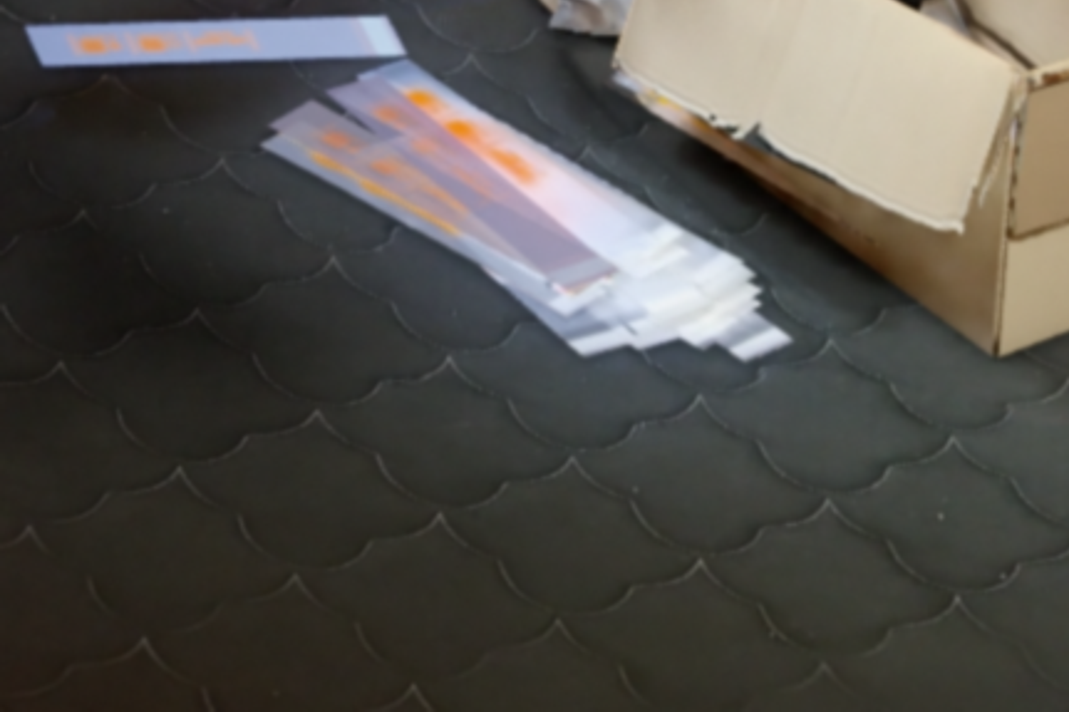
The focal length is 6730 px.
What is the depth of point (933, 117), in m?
4.204
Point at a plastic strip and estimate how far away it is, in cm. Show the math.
Position in the image: (236, 33)
Edges: (35, 46), (396, 36)
Size in pixels = √((396 - 35)² + (46 - 36)²) = 361 px
Actual size ≈ 24.5 cm
Depth = focal length × actual size / size in pixels = 6730 × 24.5 / 361 = 456.7 cm
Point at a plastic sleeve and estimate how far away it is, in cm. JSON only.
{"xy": [363, 145], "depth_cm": 431.5}
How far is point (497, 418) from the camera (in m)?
4.111
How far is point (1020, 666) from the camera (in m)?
4.004
